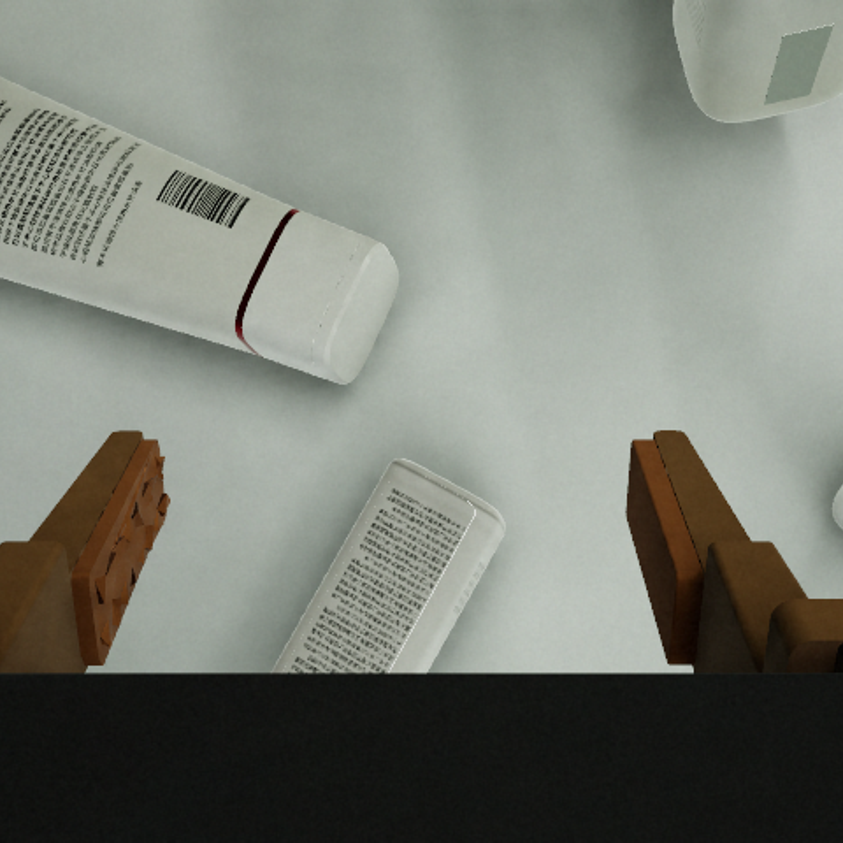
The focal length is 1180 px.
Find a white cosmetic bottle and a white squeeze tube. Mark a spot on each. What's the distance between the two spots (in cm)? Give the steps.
White cosmetic bottle: at (439, 533), depth ~ 26.4 cm
White squeeze tube: at (27, 211), depth ~ 30.4 cm
Difference across the image ~ 13.2 cm
Depth difference = 30.4 - 26.4 = 4.0 cm
Straight-line distance = sqrt(difference across the image**2 + depth difference**2) = sqrt(13.2**2 + 4.0**2) = 13.8 cm
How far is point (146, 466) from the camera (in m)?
0.153
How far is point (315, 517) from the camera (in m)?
0.301
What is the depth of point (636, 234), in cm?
30.7
